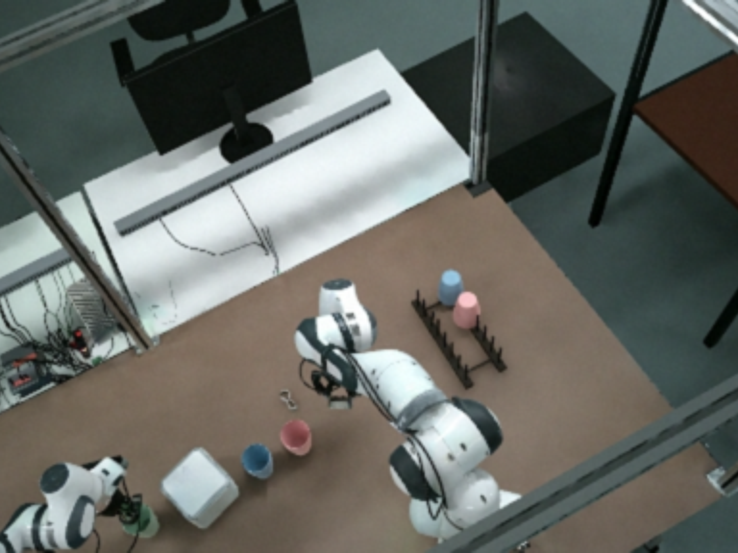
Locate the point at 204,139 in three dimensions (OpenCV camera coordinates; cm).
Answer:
(-60.6, -50.7, 279.4)

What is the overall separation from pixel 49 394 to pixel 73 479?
74.5 centimetres

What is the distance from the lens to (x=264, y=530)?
203.8 centimetres

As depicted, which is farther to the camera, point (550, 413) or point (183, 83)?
point (183, 83)

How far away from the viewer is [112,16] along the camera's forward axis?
4.689 ft

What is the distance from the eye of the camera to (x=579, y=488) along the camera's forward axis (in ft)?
2.956

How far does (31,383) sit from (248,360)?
0.681m

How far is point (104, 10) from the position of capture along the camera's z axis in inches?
55.54

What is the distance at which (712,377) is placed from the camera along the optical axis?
2.941 metres

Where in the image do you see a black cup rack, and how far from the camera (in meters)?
(491, 352), 2.234 meters

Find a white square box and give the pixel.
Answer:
(185,486)

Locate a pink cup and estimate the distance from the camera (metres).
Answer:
(471, 308), 2.201 metres

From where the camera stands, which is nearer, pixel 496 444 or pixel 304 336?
pixel 496 444

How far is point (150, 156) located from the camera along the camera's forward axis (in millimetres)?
2774

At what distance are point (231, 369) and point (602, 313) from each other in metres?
1.582

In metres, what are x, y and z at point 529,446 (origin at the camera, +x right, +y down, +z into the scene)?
(0.434, 0.462, 2.102)

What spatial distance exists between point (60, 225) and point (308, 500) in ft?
3.178

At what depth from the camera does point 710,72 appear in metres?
2.734

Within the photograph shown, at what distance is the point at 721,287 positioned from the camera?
3131mm

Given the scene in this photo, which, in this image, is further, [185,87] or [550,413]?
[185,87]
